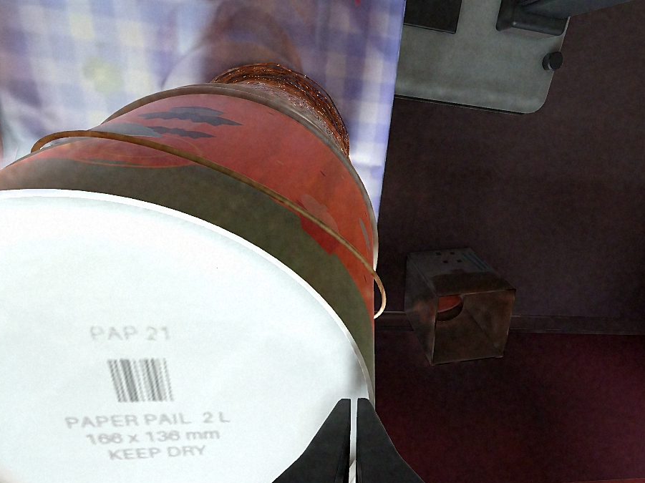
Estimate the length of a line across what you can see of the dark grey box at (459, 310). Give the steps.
Physical size ≈ 39.3 cm
Edges: (455, 249), (464, 362)
Apparent size = √((464 − 455)² + (362 − 249)²) = 113 px
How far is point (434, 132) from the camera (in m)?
1.168
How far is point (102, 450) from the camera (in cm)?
10.9
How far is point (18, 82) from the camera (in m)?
0.378
